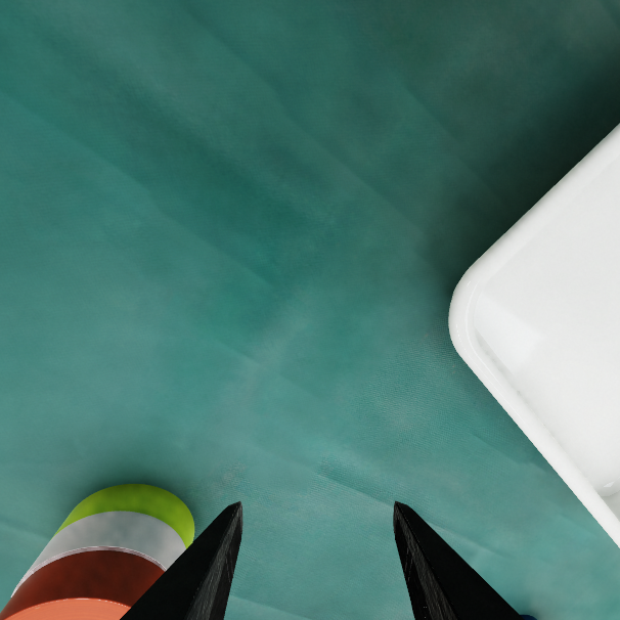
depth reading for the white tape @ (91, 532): 0.14 m
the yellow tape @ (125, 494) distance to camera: 0.16 m
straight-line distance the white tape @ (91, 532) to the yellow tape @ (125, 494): 0.02 m
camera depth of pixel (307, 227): 0.15 m
